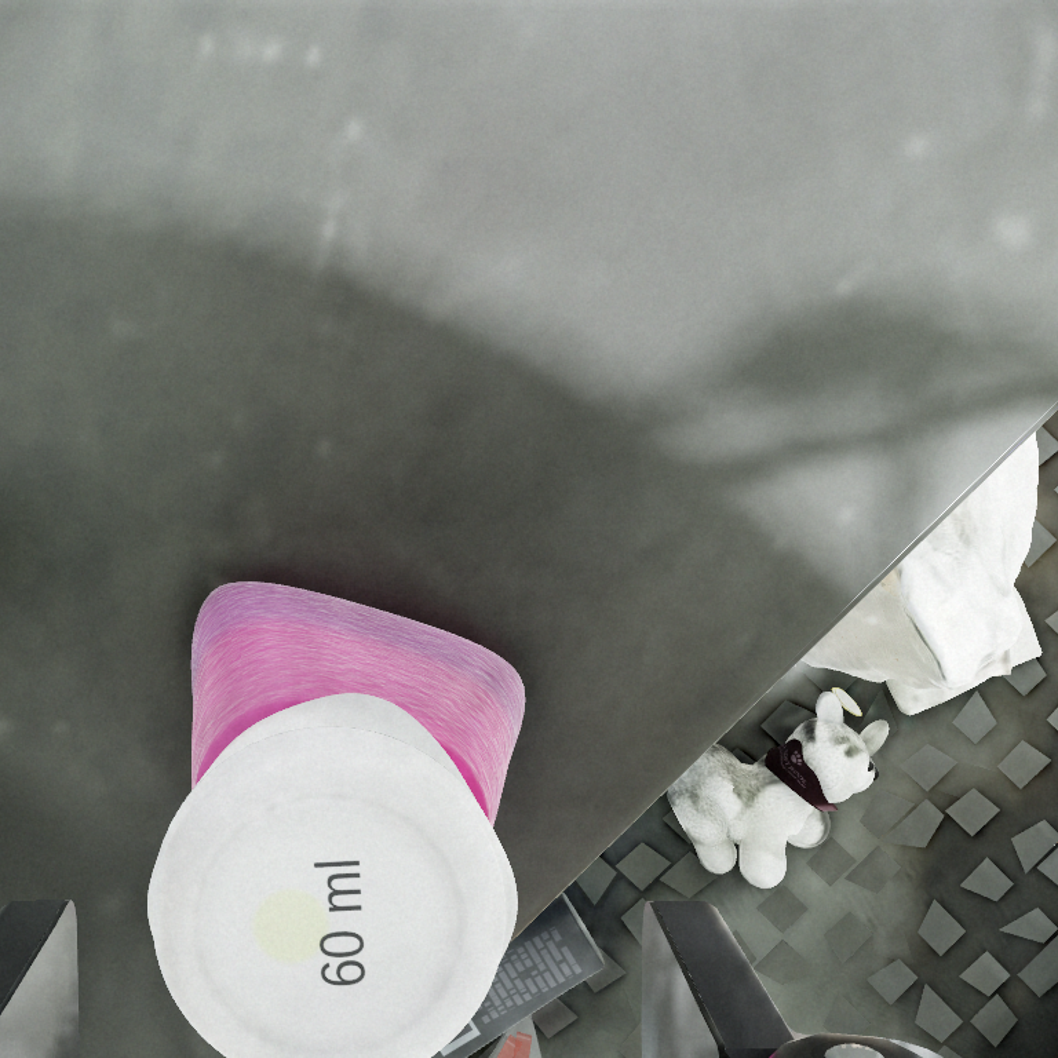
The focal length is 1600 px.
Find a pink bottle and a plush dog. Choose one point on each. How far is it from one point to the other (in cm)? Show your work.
Pink bottle: at (372, 854), depth ≈ 16.8 cm
Plush dog: at (769, 820), depth ≈ 115.3 cm
Difference in the image plane ≈ 33.2 cm
Depth difference = 115.3 - 16.8 = 98.5 cm
Total distance = √(difference in the image plane² + depth difference²) = √(33.2² + 98.5²) = 103.9 cm
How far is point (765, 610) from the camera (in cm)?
27.0
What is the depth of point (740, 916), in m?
1.219
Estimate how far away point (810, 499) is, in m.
0.268
